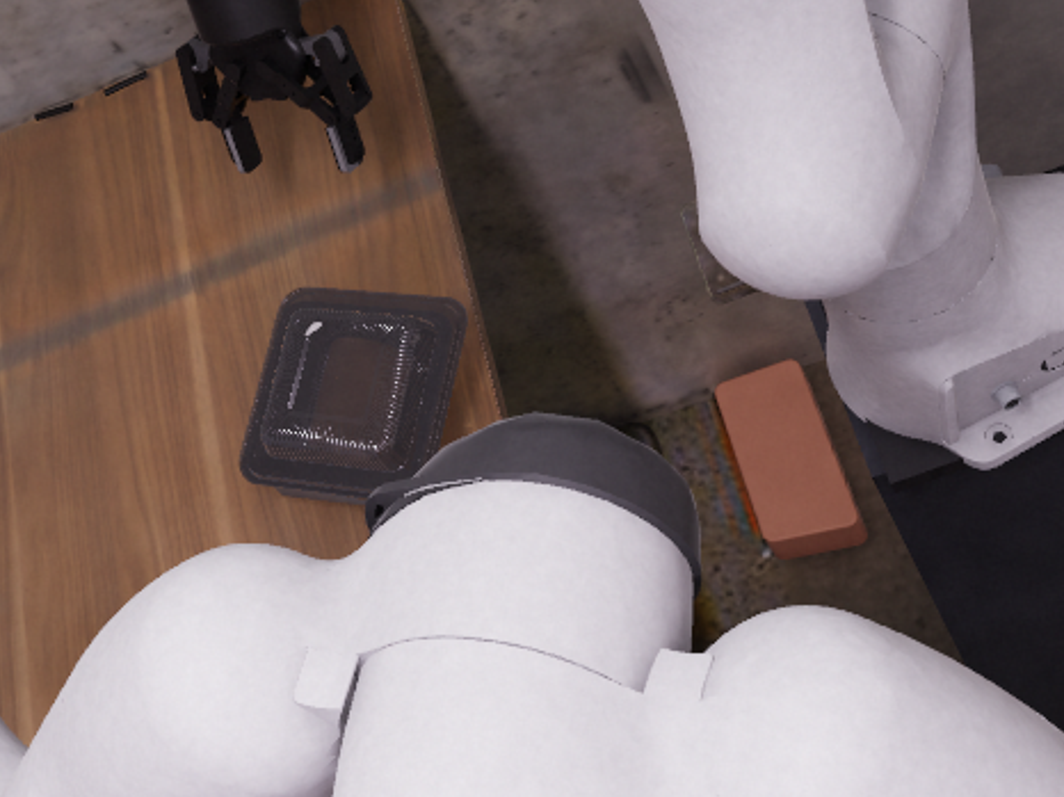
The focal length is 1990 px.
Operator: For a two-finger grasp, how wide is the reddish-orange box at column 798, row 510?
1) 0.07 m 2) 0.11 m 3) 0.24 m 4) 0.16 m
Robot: 2
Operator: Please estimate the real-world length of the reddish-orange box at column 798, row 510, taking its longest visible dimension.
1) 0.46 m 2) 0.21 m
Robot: 2
